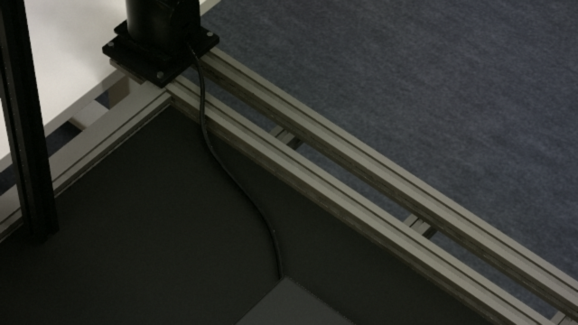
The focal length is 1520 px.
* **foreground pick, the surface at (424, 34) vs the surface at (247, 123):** The surface at (247, 123)
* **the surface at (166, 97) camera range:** 1.97 m
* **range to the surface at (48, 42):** 2.10 m
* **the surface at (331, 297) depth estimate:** 1.80 m
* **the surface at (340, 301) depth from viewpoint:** 1.79 m
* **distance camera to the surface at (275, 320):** 1.69 m
